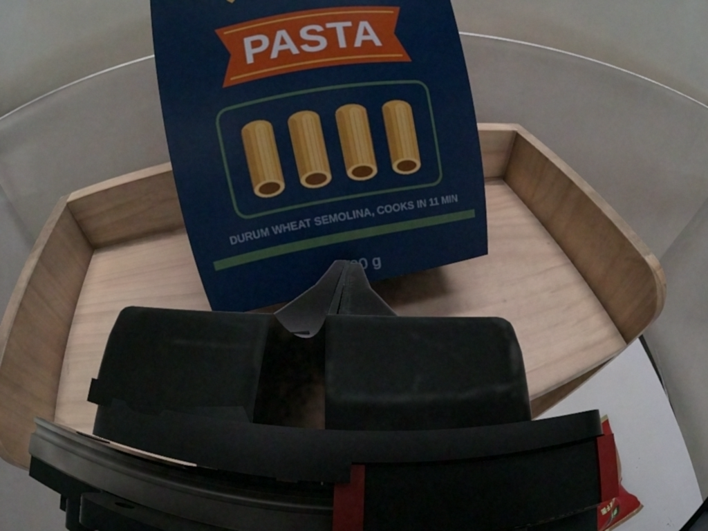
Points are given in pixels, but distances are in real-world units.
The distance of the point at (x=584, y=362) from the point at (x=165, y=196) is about 0.303 meters.
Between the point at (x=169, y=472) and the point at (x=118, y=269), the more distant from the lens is the point at (x=118, y=269).
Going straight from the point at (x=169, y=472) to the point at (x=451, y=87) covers 0.167 meters.
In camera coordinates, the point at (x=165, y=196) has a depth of 0.216 meters.
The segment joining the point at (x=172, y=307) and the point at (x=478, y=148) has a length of 0.200 meters.
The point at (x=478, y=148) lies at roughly 0.150 meters from the camera.
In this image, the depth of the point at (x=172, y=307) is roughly 0.191 meters.
